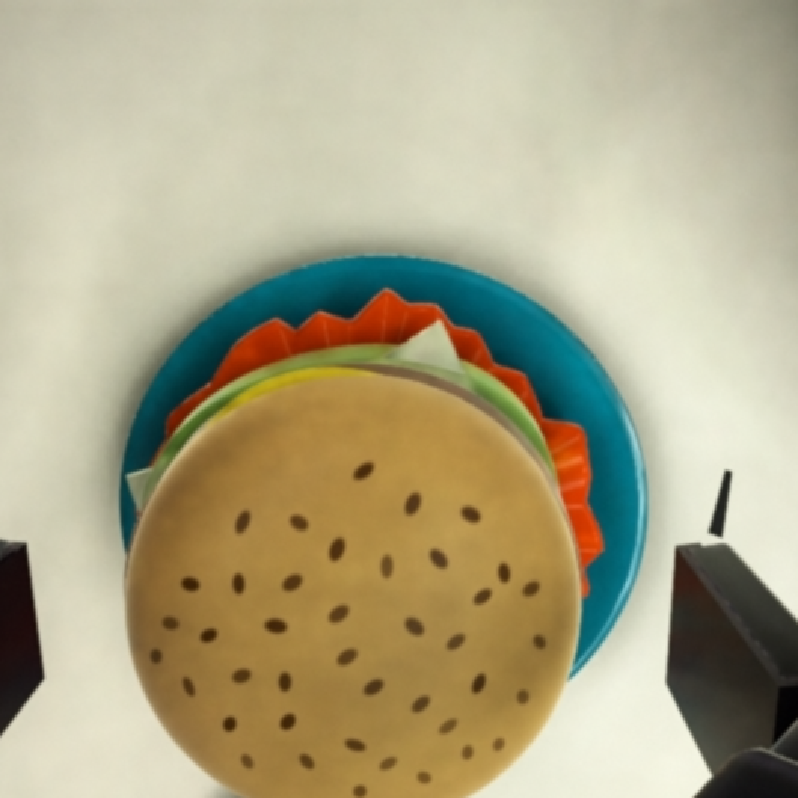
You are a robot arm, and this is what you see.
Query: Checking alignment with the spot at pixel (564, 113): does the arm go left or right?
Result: My answer: right.
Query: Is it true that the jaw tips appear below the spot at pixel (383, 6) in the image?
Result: Yes.
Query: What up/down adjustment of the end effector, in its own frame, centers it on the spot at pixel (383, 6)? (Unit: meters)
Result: 0.085 m up.
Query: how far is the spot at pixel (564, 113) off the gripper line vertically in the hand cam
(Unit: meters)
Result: A correction of 0.068 m up.
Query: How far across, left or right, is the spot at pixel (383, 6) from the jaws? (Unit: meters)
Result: It's 0.003 m right.
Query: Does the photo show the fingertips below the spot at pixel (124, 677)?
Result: No.
